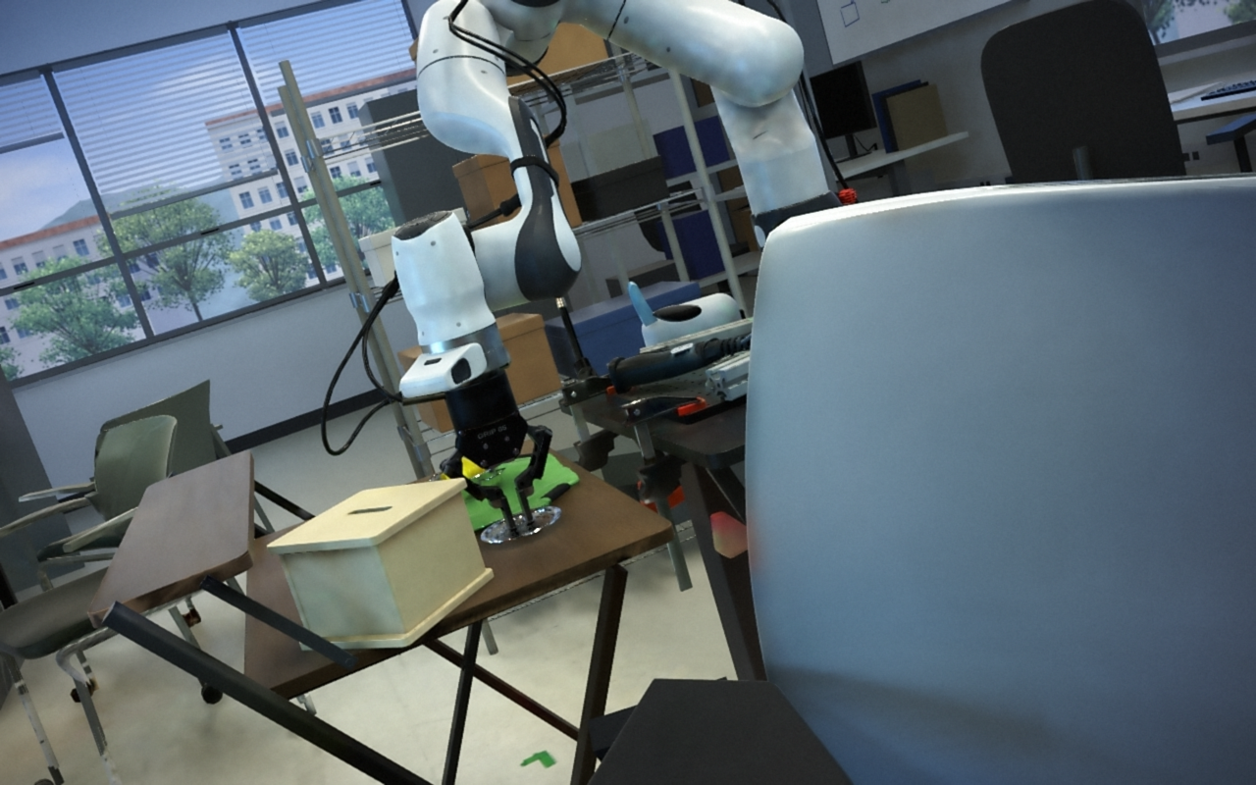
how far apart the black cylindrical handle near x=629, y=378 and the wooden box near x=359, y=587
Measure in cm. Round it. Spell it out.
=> sixty centimetres
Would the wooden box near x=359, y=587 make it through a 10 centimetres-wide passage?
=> no
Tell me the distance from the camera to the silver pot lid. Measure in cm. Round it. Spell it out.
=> one hundred twenty-eight centimetres
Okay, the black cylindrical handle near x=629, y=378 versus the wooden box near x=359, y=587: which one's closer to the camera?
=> the wooden box
